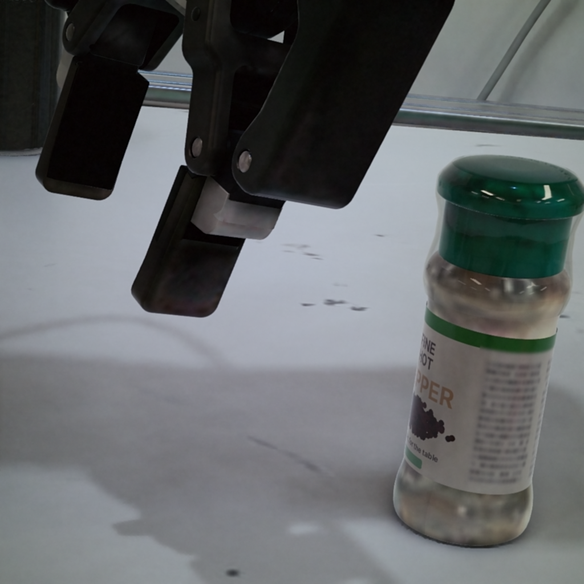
The green capped spice bottle at pixel (453, 466) and the point at (219, 131): distance? Use metres.
0.12
The point at (386, 192) and the point at (504, 133): distance? Use metres.
0.34
The point at (520, 359) and the point at (277, 212): distance? Use metres.
0.08
The point at (401, 213) and the point at (549, 543): distance? Use metres.
0.34
